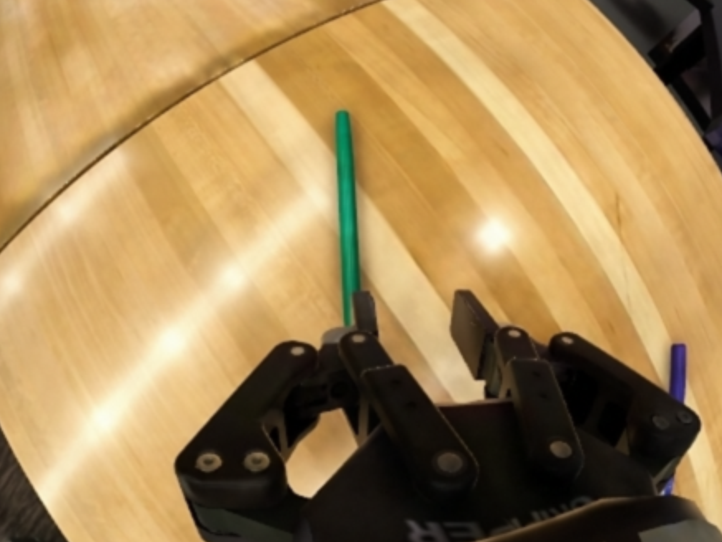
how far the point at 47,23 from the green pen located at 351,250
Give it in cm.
approximately 34.8 centimeters
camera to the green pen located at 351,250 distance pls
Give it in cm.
approximately 20.8 centimeters
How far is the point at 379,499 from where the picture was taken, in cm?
approximately 6.7 centimeters
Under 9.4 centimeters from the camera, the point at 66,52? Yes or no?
no
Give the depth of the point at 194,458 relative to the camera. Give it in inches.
approximately 2.8 inches
